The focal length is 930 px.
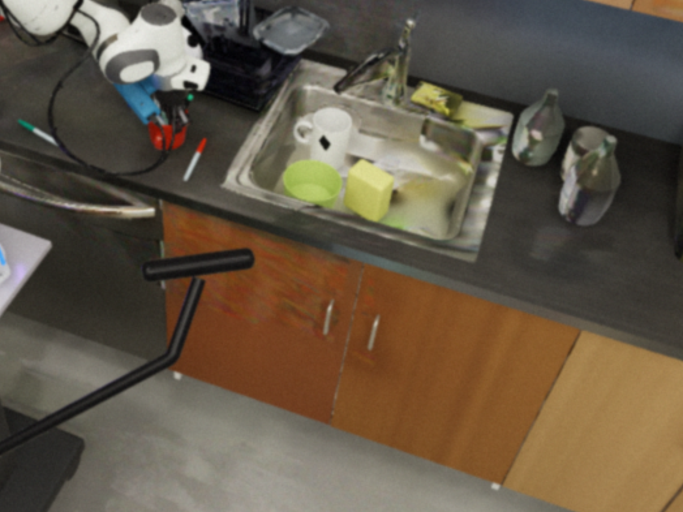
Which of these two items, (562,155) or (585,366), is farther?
(562,155)

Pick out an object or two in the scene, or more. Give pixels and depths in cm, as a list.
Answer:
- yellow sponge (373, 180): 217.5 cm

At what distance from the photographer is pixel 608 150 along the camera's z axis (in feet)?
6.45

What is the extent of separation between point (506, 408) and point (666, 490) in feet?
1.38

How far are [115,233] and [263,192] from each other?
43.3cm

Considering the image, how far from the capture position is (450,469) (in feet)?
8.69

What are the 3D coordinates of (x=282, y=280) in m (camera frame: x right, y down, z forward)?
(-0.140, 0.057, 2.171)

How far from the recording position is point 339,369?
2360 mm

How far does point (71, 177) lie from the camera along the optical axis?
83.87 inches

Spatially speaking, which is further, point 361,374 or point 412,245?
point 361,374

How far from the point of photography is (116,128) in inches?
83.90

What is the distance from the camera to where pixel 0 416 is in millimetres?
2150

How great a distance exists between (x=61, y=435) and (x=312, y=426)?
0.70m

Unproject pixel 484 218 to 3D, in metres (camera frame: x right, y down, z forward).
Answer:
(0.309, -0.085, 2.075)

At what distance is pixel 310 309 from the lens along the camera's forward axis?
2218 mm

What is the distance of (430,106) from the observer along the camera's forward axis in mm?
2282

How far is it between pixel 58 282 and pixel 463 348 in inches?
43.03

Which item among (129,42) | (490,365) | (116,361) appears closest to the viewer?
(129,42)
